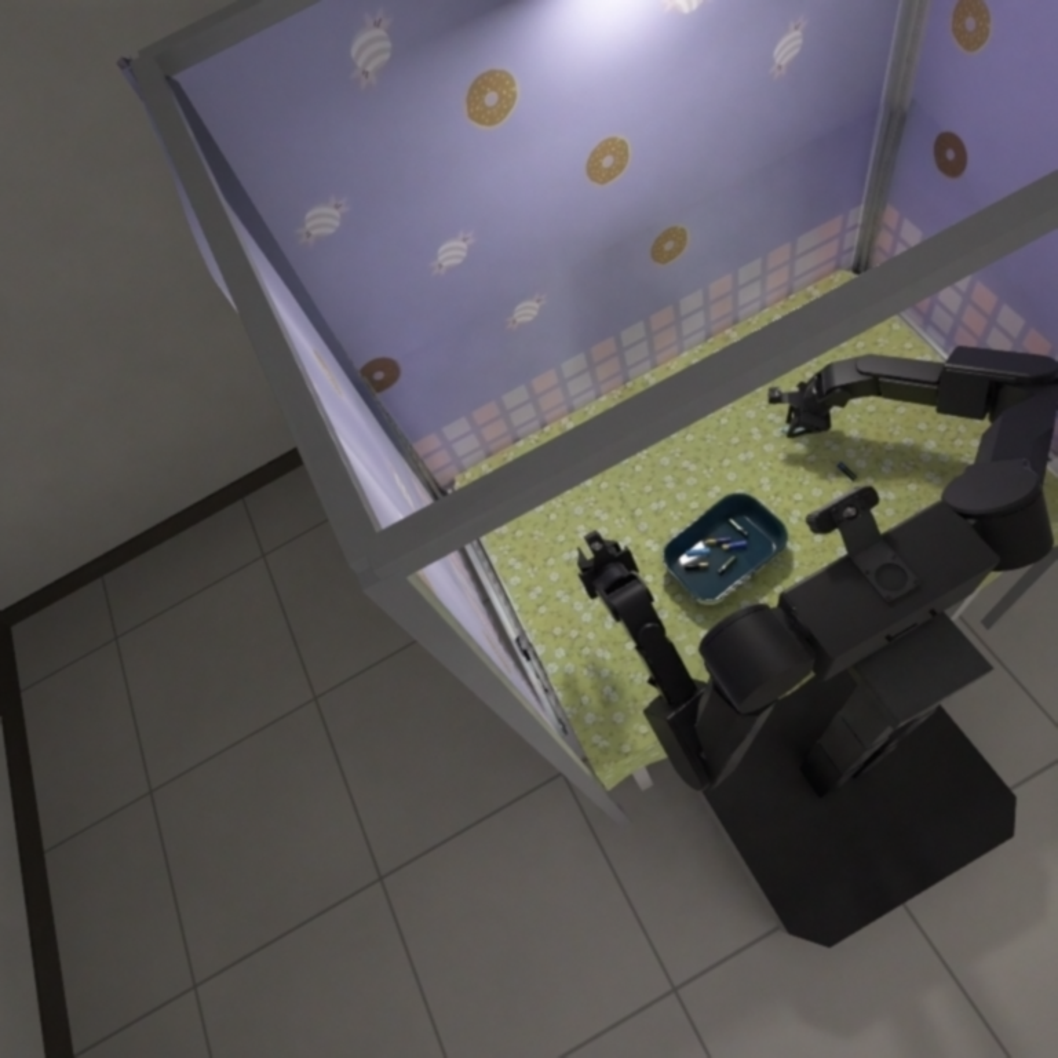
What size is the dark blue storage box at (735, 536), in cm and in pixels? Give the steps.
Physical size ≈ 23.6 cm
Opposite edges: (680, 582), (769, 509)
Size in the image = √((769 − 680)² + (582 − 509)²) = 115 px
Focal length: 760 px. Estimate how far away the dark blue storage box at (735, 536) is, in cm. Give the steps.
Distance from the camera = focal length × physical size ÷ size in the image = 760 × 23.6 ÷ 115 = 156.0 cm
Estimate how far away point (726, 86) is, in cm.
133.7
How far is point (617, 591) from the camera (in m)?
1.294
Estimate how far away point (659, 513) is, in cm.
168.7
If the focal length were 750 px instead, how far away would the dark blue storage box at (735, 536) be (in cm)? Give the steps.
Distance from the camera = focal length × physical size ÷ size in the image = 750 × 23.6 ÷ 115 = 153.9 cm
